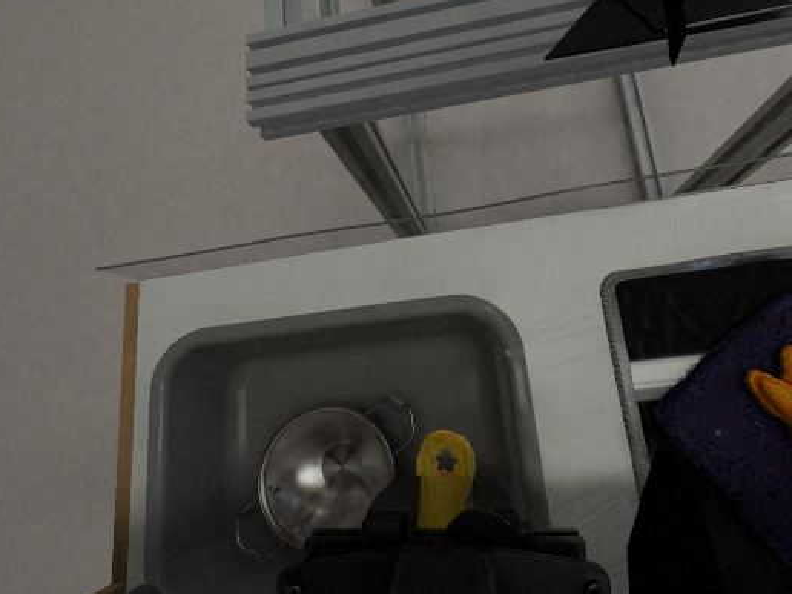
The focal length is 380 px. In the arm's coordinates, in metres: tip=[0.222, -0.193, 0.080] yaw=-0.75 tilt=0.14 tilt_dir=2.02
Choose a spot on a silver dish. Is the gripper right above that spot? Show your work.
Silver dish: at (330, 482)
Spot straight below the gripper: (462, 456)
Offset right in the image ~ -0.099 m
Offset up in the image ~ -0.021 m
Image right, in the arm's axes = (cos(yaw), sin(yaw)) = (cos(-0.75), sin(-0.75)) = (0.732, -0.682)
Image up, in the arm's axes = (-sin(yaw), cos(yaw)) = (0.682, 0.732)
Move = offset right * image right + offset up * image up = -0.099 * (0.732, -0.682) + (-0.021) * (0.682, 0.732) = (-0.087, 0.052) m
Goal = tip + move = (0.222, -0.193) + (-0.087, 0.052) = (0.135, -0.141) m
Length of the move = sqrt((-0.087)**2 + 0.052**2) = 0.101 m
Lined up (within 0.02 m)? 0.101 >= 0.02, so no
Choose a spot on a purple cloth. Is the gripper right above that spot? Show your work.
Purple cloth: at (700, 418)
Spot straight below the gripper: (462, 456)
Offset right in the image ~ 0.131 m
Offset up in the image ~ 0.037 m
Image right, in the arm's axes = (cos(yaw), sin(yaw)) = (cos(-0.75), sin(-0.75)) = (0.732, -0.682)
Image up, in the arm's axes = (-sin(yaw), cos(yaw)) = (0.682, 0.732)
Move = offset right * image right + offset up * image up = 0.131 * (0.732, -0.682) + 0.037 * (0.682, 0.732) = (0.121, -0.062) m
Goal = tip + move = (0.222, -0.193) + (0.121, -0.062) = (0.343, -0.255) m
Length of the move = sqrt(0.121**2 + (-0.062)**2) = 0.136 m
Lined up (within 0.02 m)? 0.136 >= 0.02, so no
